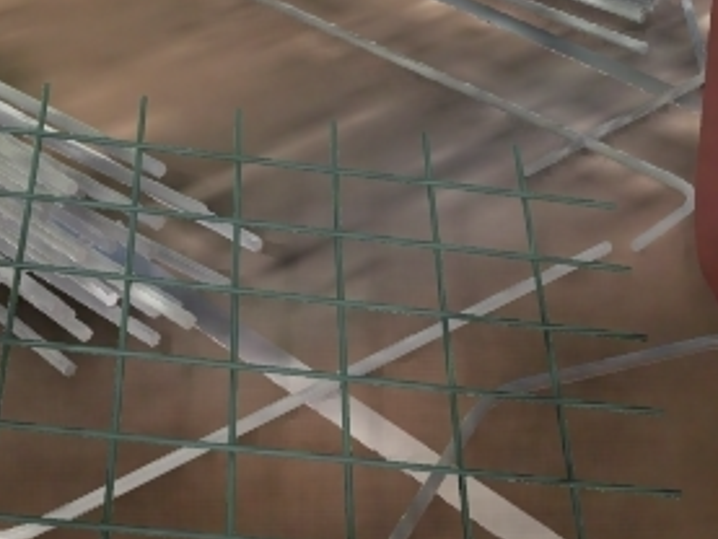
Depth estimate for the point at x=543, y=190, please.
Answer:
23.1 centimetres.
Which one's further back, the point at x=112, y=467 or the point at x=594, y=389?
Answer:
The point at x=594, y=389.
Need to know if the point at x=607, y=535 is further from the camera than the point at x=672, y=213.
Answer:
No
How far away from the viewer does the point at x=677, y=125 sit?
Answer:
Maybe 24.9 centimetres.
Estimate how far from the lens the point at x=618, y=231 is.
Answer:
It's 22.3 centimetres away.
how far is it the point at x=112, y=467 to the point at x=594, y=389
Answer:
Just about 6.3 centimetres.
